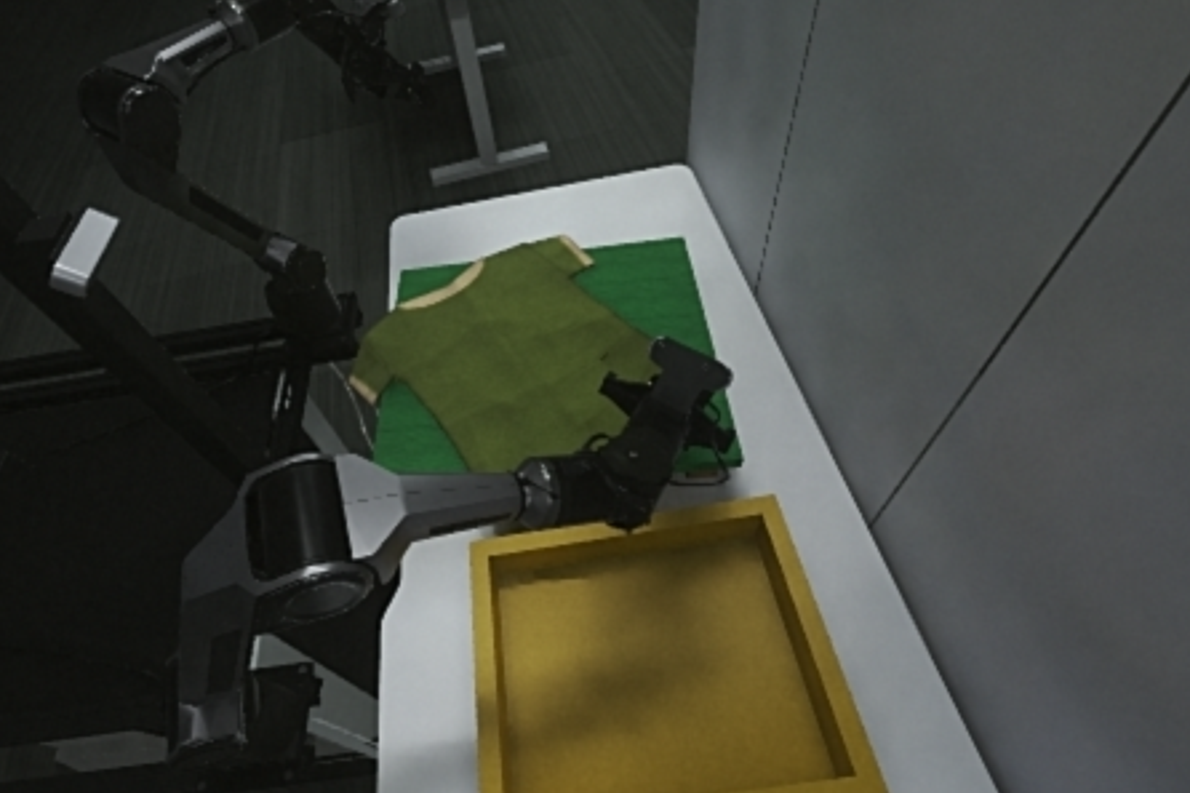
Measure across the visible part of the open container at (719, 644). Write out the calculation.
Actual size ≈ 35.9 cm
Edges: (475, 697), (832, 648)
Size in the image = √((832 − 475)² + (697 − 648)²) = 360 px
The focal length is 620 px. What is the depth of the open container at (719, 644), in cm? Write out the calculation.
Distance from the camera = focal length × actual size ÷ size in the image = 620 × 35.9 ÷ 360 = 61.8 cm
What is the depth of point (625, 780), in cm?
62.0
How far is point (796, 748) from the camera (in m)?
0.618
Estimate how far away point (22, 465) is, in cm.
93.6
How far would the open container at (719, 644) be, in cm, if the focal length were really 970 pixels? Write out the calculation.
Distance from the camera = focal length × actual size ÷ size in the image = 970 × 35.9 ÷ 360 = 96.7 cm
